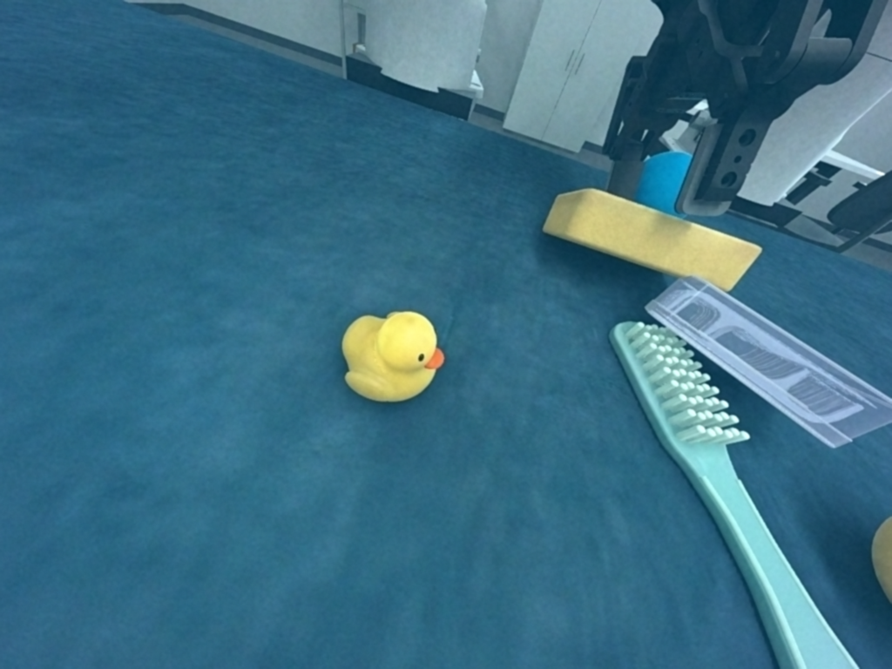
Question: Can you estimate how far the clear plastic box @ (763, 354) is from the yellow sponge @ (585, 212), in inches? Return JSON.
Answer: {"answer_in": 4.2}

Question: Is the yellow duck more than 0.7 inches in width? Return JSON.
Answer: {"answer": true}

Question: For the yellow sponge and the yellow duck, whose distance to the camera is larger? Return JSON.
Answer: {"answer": "yellow sponge"}

